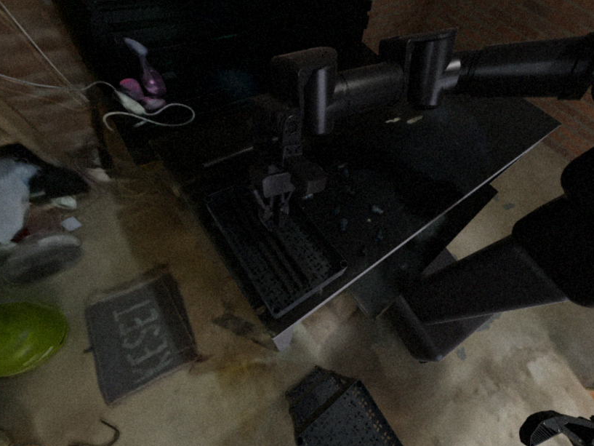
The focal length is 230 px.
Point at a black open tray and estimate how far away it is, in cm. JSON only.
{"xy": [328, 248], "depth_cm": 55.4}
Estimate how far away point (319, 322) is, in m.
1.207
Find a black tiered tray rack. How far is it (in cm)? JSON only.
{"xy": [357, 437], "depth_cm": 54.2}
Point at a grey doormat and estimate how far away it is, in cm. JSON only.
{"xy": [138, 349], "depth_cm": 103.0}
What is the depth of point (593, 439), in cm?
36.5
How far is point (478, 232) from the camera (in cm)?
163.6
